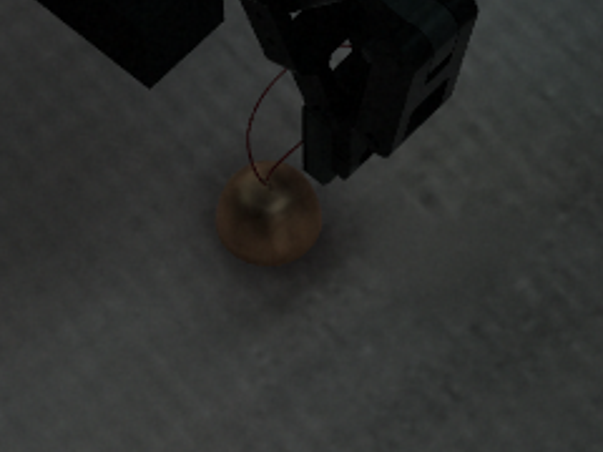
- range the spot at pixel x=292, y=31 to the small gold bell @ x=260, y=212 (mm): 125
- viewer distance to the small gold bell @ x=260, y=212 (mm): 993
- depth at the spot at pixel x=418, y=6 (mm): 849
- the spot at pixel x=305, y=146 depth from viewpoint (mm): 930
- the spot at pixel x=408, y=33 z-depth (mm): 845
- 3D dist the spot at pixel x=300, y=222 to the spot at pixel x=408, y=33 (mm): 162
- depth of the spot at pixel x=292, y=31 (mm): 877
